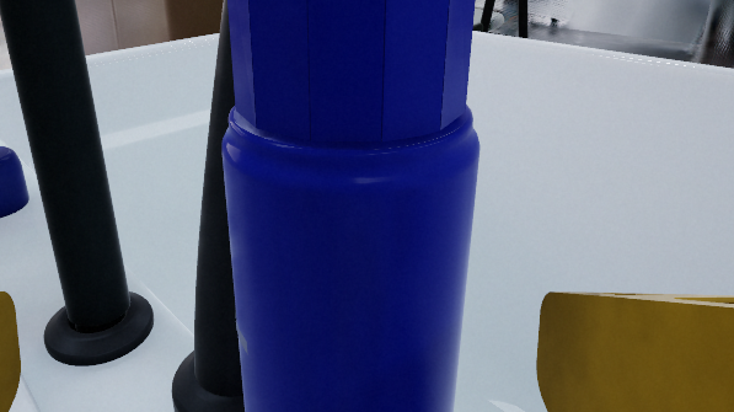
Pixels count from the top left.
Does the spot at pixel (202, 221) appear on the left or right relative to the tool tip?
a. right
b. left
b.
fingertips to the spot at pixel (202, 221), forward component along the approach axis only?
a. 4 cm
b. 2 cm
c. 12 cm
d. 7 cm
d.
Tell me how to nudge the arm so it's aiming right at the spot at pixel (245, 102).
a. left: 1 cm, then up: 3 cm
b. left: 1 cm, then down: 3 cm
a.
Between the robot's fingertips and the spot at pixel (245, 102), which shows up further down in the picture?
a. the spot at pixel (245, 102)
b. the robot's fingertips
b.
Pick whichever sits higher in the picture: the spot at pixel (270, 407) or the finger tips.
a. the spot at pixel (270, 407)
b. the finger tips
b.
